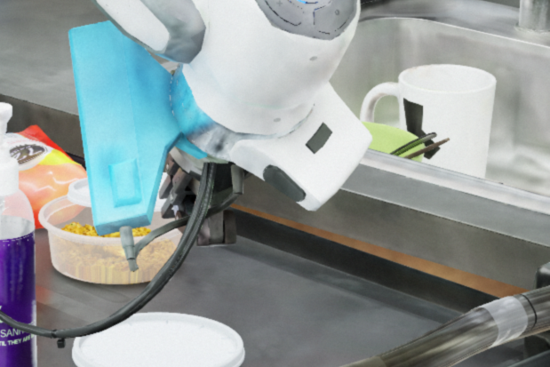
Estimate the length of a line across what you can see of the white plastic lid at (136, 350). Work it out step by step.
True size ≈ 11.8 cm
Edges: (71, 350), (244, 350)
Size in the image = 244 − 71 = 173 px
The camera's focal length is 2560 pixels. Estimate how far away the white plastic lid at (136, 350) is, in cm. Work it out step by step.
Distance from the camera = focal length × true size ÷ size in the image = 2560 × 11.8 ÷ 173 = 174.6 cm
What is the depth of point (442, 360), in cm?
149.9
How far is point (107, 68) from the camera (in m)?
1.622
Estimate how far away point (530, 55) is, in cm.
240.6
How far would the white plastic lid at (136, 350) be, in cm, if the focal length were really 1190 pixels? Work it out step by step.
Distance from the camera = focal length × true size ÷ size in the image = 1190 × 11.8 ÷ 173 = 81.2 cm
